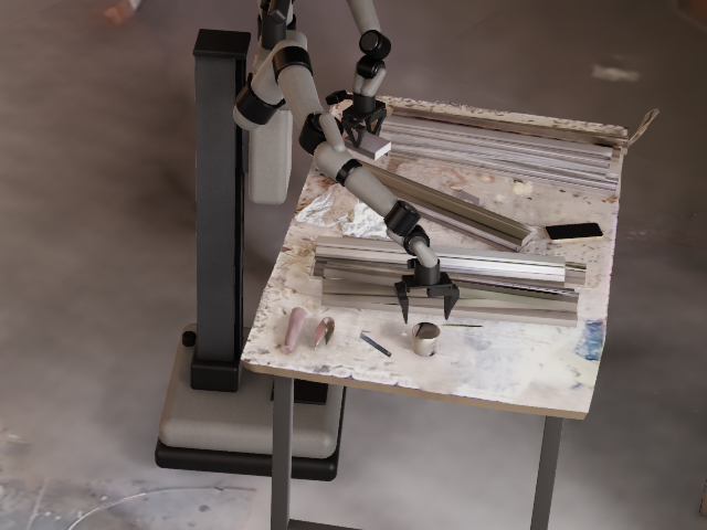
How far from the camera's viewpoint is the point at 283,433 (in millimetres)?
4222

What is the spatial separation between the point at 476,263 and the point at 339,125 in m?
0.518

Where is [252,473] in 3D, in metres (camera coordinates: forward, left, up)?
(4.836, 0.269, -0.554)

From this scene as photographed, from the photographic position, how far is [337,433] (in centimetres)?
483.8

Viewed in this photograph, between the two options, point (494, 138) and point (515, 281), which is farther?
point (494, 138)

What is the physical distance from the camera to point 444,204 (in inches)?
176.05

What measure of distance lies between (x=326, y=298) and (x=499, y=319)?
1.319 ft

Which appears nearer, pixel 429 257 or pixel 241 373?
pixel 429 257

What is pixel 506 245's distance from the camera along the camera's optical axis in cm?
438.2

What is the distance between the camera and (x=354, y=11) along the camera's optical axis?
4528 mm

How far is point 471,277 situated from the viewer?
168.79 inches

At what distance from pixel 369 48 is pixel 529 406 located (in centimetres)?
105.1

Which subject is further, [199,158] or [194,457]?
[194,457]

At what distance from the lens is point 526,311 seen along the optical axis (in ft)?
13.726

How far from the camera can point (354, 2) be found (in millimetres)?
4529

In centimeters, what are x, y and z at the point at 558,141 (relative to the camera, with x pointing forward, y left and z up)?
(471.7, -53.2, 32.0)

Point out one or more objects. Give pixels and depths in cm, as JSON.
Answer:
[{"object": "grey cup", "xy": [423, 332], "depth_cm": 409.6}, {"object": "wide dark brown moulding", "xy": [420, 197], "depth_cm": 449.5}, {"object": "long grey strips", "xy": [533, 295], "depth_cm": 416.0}, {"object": "long grey moulding", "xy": [548, 265], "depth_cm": 430.5}, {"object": "grey block", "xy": [373, 146], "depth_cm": 458.4}]

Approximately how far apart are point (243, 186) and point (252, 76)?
316mm
